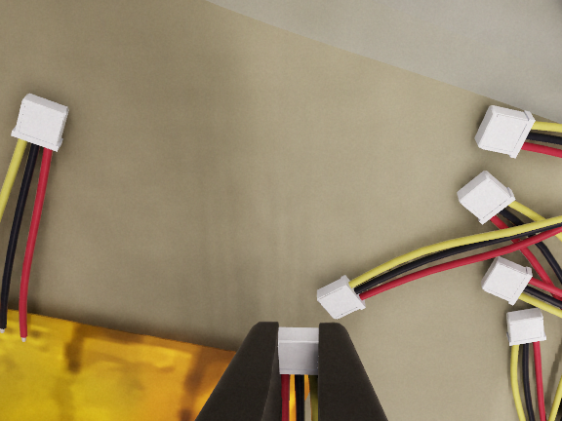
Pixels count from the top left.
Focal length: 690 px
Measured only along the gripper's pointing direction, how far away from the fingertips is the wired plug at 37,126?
Roughly 2.5 centimeters
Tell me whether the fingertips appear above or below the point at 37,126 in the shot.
Below
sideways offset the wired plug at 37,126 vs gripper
3.9 centimeters to the left
